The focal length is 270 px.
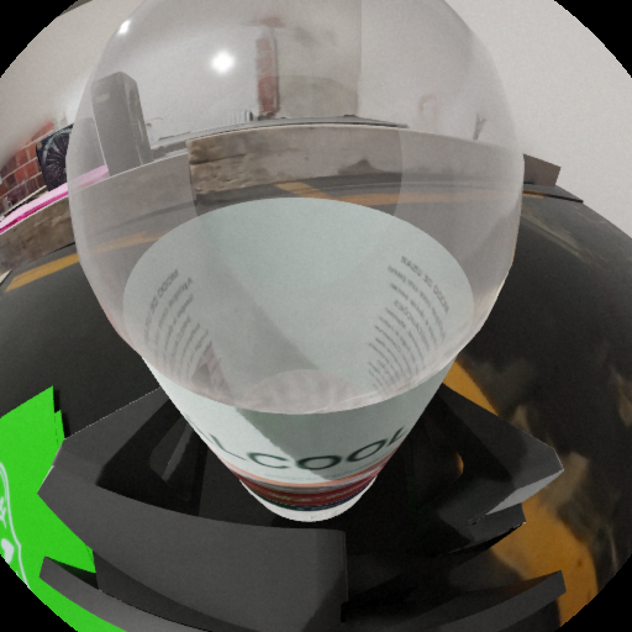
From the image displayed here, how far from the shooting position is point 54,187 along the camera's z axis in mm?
930

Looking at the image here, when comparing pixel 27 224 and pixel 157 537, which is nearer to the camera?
pixel 157 537

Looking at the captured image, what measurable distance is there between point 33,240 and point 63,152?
1153mm

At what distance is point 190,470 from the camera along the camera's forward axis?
86mm

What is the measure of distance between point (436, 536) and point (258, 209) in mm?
128

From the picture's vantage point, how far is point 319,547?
0.034 m

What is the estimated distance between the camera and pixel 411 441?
9.3cm

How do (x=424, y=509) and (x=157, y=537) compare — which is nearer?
(x=157, y=537)

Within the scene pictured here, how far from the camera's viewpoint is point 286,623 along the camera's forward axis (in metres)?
0.022

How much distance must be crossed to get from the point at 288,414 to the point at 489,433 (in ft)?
0.181

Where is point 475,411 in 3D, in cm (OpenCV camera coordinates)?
(4.5, 2.7, 6.5)

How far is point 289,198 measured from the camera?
9.1 cm

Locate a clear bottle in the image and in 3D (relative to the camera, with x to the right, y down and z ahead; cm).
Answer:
[221, 158], at (-3.0, -5.0, 7.4)

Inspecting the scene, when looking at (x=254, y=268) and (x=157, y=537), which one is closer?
(x=157, y=537)

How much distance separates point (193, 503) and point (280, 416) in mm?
88

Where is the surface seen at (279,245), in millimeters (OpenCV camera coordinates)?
(-14, -28, 103)

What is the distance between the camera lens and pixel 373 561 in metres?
0.059

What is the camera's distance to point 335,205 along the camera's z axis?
3.62 inches
